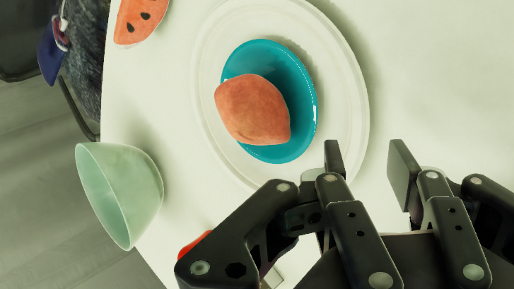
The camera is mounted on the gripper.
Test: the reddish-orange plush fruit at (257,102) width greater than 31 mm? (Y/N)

Y

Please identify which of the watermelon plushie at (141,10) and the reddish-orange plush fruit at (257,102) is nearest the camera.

the reddish-orange plush fruit

